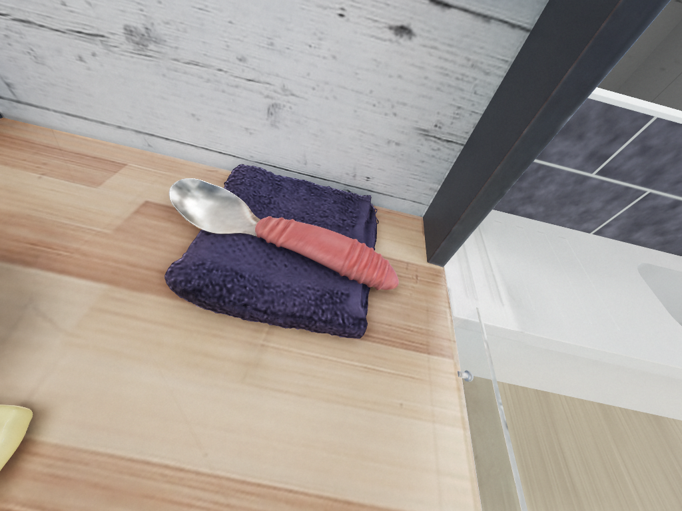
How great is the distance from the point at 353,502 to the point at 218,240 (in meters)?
0.133

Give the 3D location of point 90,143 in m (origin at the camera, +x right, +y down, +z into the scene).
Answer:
(-0.185, -0.083, 0.188)

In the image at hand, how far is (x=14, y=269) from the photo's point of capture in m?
0.122

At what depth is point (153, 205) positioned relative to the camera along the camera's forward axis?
0.531ft

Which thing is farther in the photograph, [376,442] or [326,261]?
[326,261]

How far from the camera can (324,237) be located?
136 mm

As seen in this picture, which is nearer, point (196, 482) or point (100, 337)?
point (196, 482)

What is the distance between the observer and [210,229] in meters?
0.142

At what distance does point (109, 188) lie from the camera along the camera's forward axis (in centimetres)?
16.4

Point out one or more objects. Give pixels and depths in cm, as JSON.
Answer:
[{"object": "spoon", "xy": [361, 266], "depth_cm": 13.3}]

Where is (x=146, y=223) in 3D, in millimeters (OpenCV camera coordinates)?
(-117, -19, 152)

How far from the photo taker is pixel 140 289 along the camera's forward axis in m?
0.127

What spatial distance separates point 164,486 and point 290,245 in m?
0.103

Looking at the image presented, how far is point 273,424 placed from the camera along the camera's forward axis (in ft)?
0.338

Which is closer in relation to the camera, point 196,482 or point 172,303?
point 196,482

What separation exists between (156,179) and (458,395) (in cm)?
22.9

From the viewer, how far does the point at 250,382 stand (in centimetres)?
11.1

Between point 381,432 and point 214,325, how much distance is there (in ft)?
0.295
